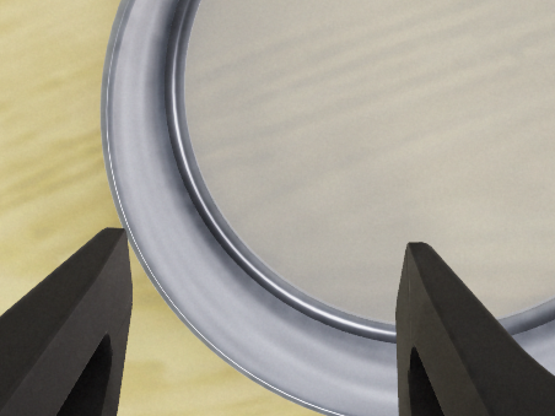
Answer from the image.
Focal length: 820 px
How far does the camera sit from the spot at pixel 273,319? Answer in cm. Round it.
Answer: approximately 23 centimetres
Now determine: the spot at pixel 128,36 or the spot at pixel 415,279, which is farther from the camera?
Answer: the spot at pixel 128,36
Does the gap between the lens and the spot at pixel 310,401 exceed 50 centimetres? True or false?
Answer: false
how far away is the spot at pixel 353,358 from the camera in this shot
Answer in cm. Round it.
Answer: approximately 23 centimetres
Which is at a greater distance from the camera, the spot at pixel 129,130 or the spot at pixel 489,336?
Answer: the spot at pixel 129,130
